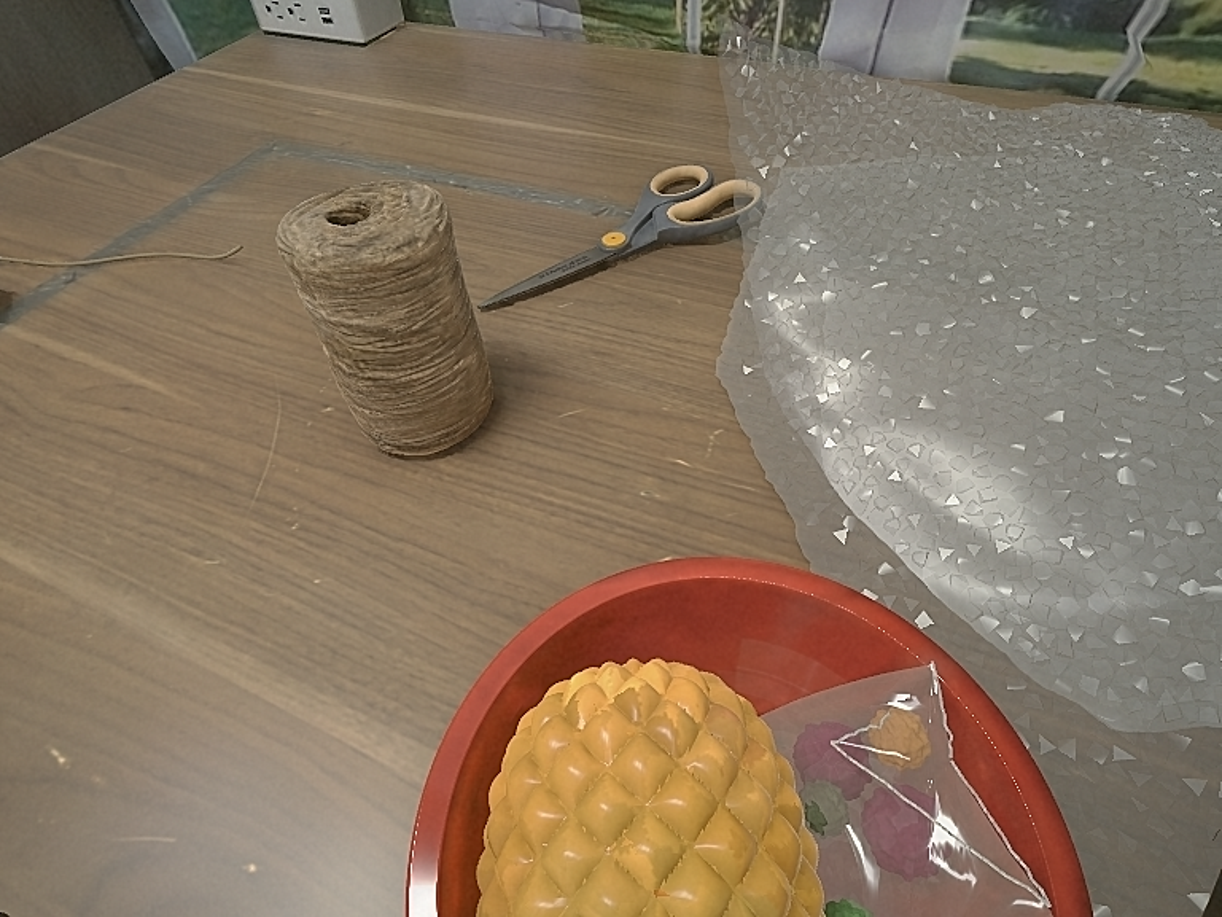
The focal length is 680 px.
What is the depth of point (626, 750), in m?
0.154
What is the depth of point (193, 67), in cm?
67.9
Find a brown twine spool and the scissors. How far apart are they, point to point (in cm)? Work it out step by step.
Brown twine spool: pixel (350, 255), depth ≈ 25.4 cm
Scissors: pixel (662, 222), depth ≈ 42.7 cm
Difference in the image plane ≈ 14.8 cm
Depth difference = 42.7 − 25.4 = 17.3 cm
Distance = √(difference in the image plane² + depth difference²) = √(14.8² + 17.3²) = 22.8 cm
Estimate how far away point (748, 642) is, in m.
0.232
